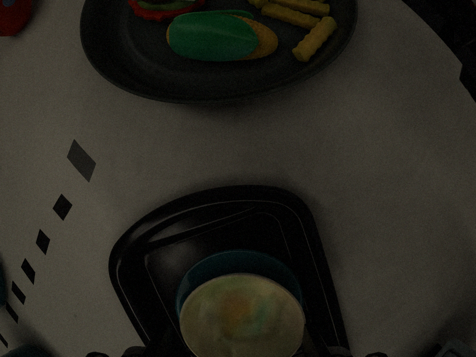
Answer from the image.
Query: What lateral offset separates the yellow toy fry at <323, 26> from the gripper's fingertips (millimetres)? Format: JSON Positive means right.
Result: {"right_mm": 70}
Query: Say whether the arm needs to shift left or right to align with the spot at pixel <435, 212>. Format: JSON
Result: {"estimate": "right"}
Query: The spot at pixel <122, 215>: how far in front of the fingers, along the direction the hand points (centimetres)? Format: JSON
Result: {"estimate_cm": 3}
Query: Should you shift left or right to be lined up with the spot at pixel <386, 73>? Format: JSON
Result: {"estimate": "right"}
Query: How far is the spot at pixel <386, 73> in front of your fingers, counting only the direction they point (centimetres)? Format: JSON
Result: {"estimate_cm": 3}
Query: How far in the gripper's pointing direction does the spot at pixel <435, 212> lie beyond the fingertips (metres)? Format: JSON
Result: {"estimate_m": 0.03}
